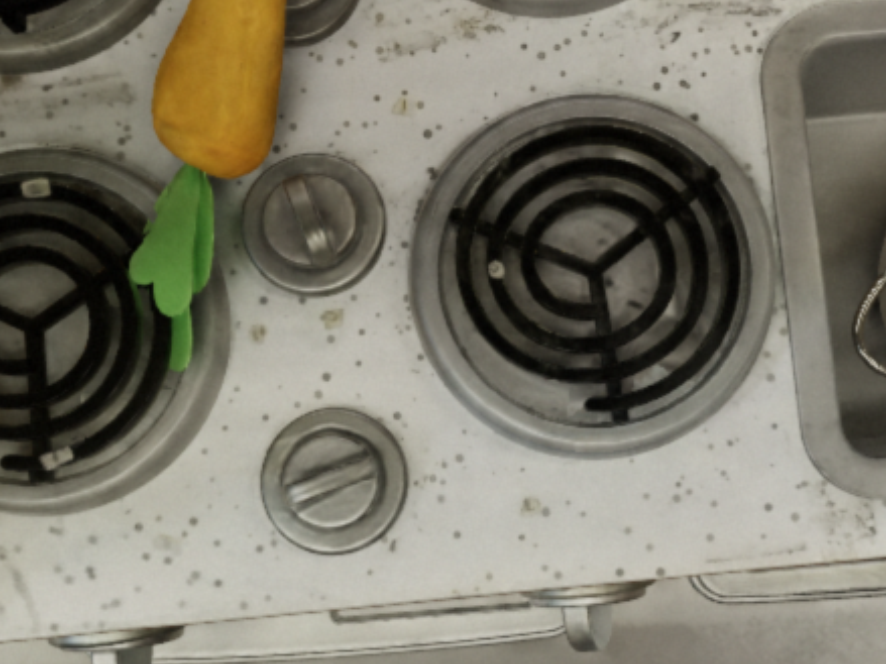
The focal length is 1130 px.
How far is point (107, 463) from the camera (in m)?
0.401
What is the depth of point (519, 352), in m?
0.398
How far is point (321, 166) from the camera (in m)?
0.416
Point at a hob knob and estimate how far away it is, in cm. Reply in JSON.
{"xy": [313, 223], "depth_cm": 39.8}
